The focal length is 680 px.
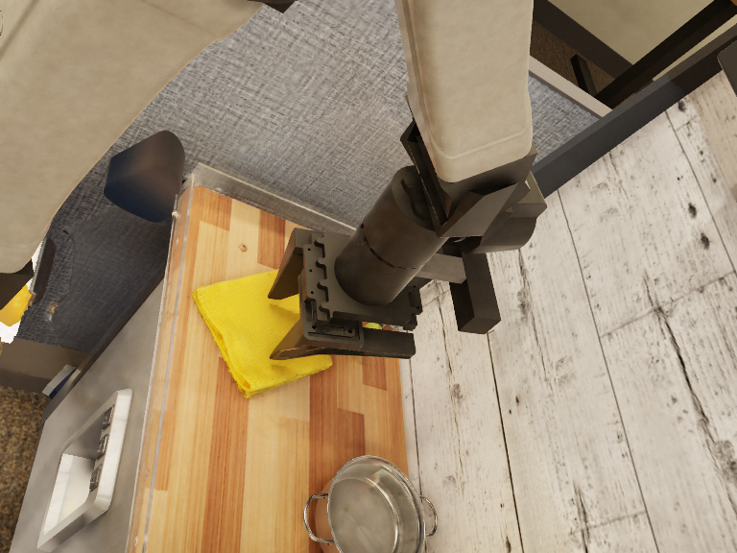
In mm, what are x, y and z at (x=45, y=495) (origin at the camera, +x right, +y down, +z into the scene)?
(-370, 251, 777)

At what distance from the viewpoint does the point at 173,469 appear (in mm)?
497

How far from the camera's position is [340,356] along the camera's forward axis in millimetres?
648

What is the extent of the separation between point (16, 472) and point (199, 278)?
0.530 meters

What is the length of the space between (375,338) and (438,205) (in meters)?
0.148

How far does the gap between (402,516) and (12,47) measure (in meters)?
0.482

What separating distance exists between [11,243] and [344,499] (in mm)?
360

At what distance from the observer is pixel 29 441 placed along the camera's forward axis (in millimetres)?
944

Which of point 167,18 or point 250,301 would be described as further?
point 250,301

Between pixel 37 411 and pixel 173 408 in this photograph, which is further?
pixel 37 411

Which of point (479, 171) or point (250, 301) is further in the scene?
point (250, 301)

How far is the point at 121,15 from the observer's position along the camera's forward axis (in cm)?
21.9

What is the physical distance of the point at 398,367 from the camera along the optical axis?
2.260 ft

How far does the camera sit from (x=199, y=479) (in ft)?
1.658

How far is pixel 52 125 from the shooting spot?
0.850 ft

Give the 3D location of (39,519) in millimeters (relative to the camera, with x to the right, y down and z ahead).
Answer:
(-369, 273, 760)

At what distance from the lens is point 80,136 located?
0.269m
